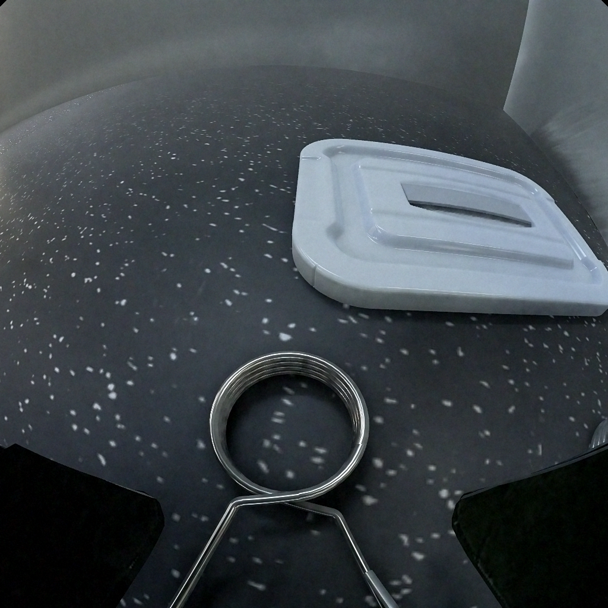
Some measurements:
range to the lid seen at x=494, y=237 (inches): 6.7
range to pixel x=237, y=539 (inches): 3.3
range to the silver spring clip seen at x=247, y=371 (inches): 4.4
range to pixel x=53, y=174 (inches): 11.4
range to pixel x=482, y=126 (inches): 16.8
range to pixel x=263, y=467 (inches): 4.0
